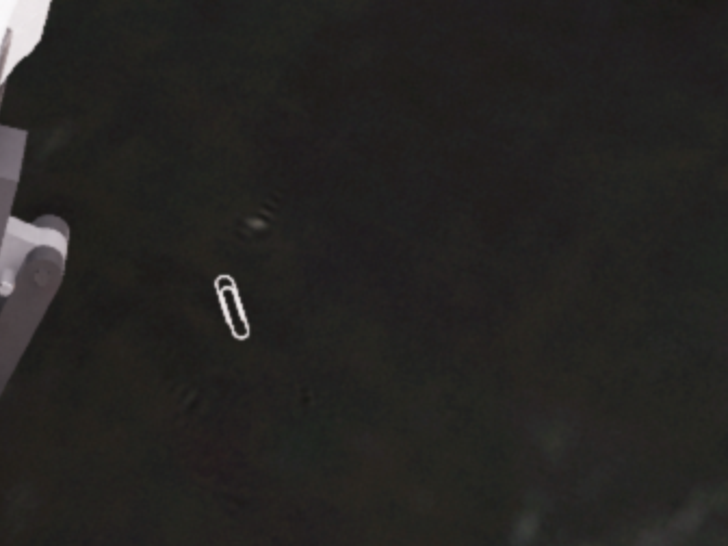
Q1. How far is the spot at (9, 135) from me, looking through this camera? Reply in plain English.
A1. Roughly 66.9 centimeters.

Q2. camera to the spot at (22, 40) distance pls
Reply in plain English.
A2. Around 68.4 centimeters.

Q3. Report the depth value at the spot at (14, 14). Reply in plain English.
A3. Looks like 66.3 centimeters.

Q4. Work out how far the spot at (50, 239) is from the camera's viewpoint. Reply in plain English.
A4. It's roughly 75.5 centimeters from the lens.

